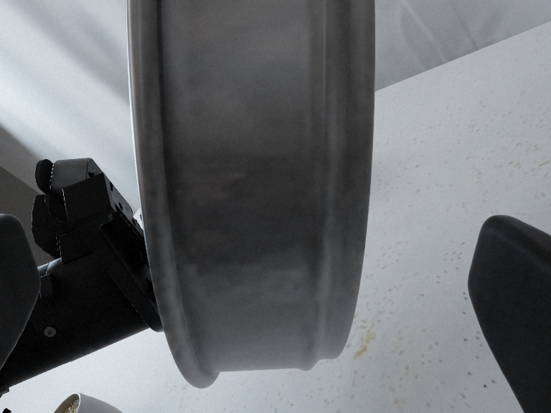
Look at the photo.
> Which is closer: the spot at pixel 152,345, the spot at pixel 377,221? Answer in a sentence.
The spot at pixel 377,221 is nearer.
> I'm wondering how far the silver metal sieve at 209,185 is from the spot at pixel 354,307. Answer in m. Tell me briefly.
About 0.050 metres, straight-line.
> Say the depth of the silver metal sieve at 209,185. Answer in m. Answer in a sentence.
The depth is 0.091 metres.
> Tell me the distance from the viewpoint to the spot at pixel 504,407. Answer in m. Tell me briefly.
About 0.264 metres from the camera.
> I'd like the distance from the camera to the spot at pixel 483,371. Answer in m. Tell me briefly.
Roughly 0.285 metres from the viewpoint.
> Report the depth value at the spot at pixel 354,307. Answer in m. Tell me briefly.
Roughly 0.113 metres from the viewpoint.
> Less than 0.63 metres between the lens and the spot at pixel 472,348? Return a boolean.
true
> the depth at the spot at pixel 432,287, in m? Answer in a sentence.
I'd estimate 0.356 metres.
